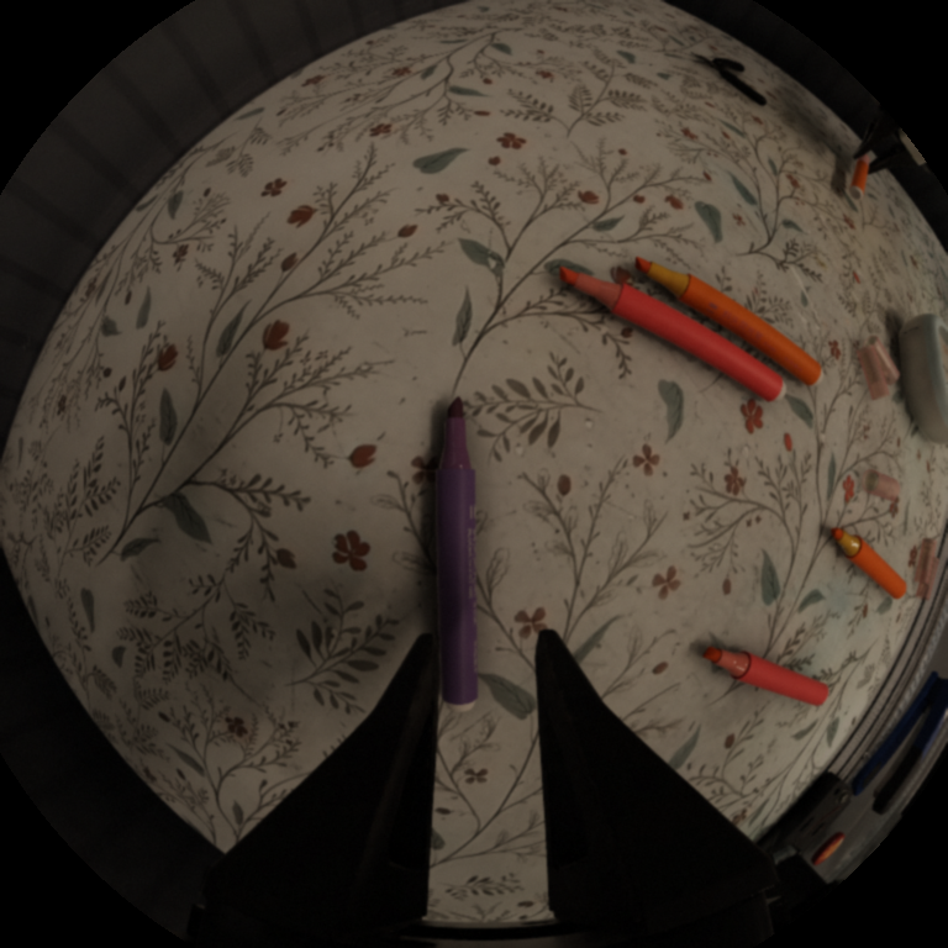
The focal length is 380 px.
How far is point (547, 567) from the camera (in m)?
0.148
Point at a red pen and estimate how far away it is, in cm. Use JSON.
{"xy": [712, 348], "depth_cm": 13.8}
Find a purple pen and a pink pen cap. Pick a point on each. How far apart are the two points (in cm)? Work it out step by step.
Purple pen: pixel (461, 670), depth ≈ 13.0 cm
Pink pen cap: pixel (868, 369), depth ≈ 14.4 cm
Offset in the image plane ≈ 29.9 cm
Depth offset = 14.4 − 13.0 = 1.4 cm
Distance = √(offset in the image plane² + depth offset²) = √(29.9² + 1.4²) = 29.9 cm
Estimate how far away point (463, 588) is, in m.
0.132
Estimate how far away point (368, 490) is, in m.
0.149
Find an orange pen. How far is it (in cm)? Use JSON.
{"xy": [809, 367], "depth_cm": 13.7}
